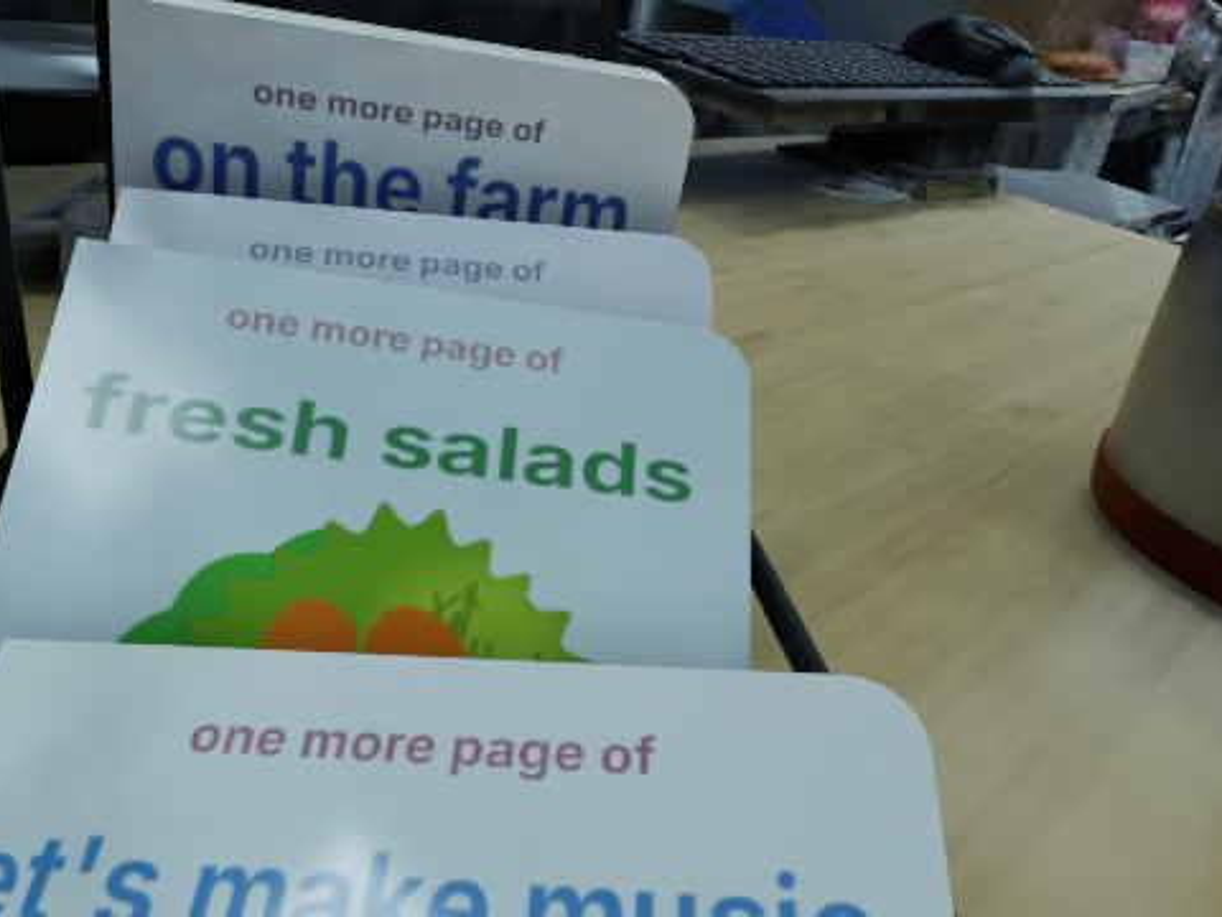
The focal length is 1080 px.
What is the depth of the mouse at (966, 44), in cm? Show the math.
Actual size ~ 8.6 cm
Endpoints: (909, 30), (1040, 63)
Apparent size = sqrt((1040 - 909)**2 + (63 - 30)**2) = 135 px
Distance from the camera = focal length * actual size / apparent size = 1080 * 8.6 / 135 = 68.8 cm
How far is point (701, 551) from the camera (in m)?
0.133
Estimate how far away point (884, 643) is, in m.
0.226
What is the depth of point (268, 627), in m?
0.121
